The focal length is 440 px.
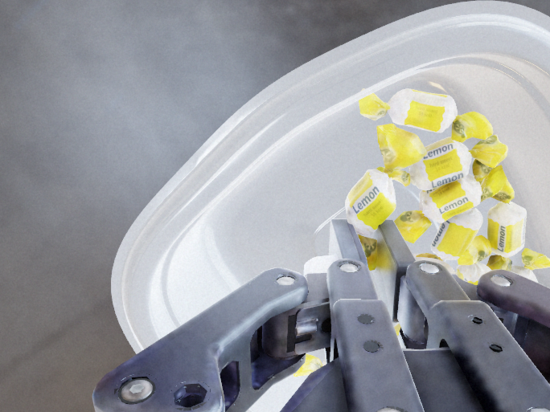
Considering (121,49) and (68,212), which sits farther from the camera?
(68,212)

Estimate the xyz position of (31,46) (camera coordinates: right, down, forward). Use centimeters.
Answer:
(-8.8, -5.8, 16.9)

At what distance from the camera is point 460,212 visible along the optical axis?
17.5 cm

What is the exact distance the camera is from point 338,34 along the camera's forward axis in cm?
16.6

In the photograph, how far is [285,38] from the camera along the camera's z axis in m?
0.167

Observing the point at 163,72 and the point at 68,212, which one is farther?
the point at 68,212

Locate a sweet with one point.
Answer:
[367,201]

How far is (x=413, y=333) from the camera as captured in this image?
0.126m

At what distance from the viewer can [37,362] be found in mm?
221

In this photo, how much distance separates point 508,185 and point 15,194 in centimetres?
20.2

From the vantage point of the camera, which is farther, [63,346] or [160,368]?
[63,346]

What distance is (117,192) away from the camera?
0.189m

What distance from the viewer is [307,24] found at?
0.541 feet

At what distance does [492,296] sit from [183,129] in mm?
127

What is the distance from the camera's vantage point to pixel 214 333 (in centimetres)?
9.6

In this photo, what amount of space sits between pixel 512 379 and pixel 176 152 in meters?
0.144

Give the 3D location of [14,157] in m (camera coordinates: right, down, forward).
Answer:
(-0.103, -0.019, 0.184)

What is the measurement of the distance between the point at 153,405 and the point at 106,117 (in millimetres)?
129
